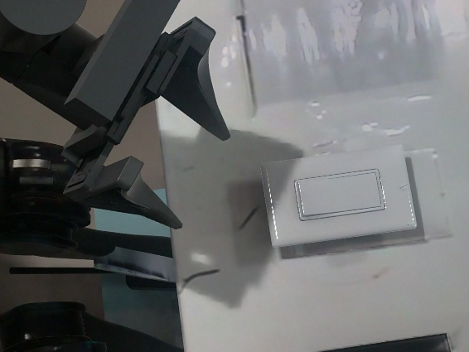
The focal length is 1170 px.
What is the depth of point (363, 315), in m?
0.90
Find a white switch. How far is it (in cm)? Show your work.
Pixel: (283, 215)
Edges: (266, 206), (409, 186)
Span in the image = sqrt((409 - 266)^2 + (206 - 186)^2) = 144 px
Real span: about 11.0 cm
Distance = focal length * real span / span in the image = 1170 * 11.0 / 144 = 89.4 cm
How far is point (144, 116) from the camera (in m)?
1.75
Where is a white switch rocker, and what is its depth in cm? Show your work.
Pixel: (355, 186)
Edges: (300, 199), (378, 189)
Span in the image = sqrt((378 - 300)^2 + (199 - 189)^2) = 79 px
Real span: about 6.0 cm
Distance = focal length * real span / span in the image = 1170 * 6.0 / 79 = 88.9 cm
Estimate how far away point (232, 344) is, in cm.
90.1
